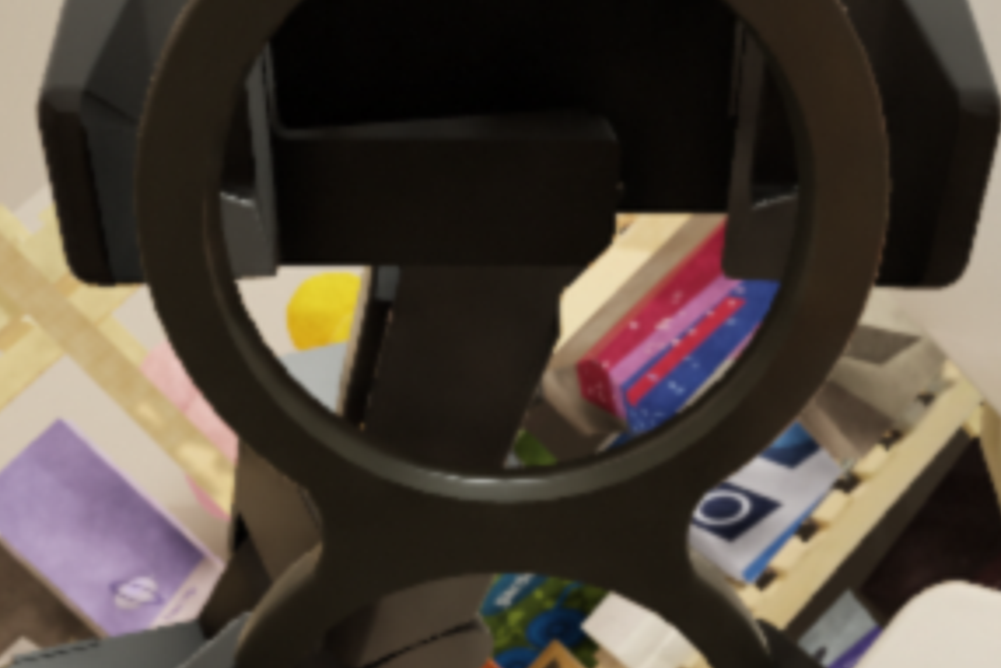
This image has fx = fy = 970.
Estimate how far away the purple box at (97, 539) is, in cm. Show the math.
Actual span ≈ 13.0 cm
Edge pixels: (56, 585), (145, 489)
Span in the image = √((145 − 56)² + (585 − 489)²) = 131 px
Depth = focal length × actual span ÷ span in the image = 970 × 13.0 ÷ 131 = 96.3 cm
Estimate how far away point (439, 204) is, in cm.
14.8
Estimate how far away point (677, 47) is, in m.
0.158
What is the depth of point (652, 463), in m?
0.083
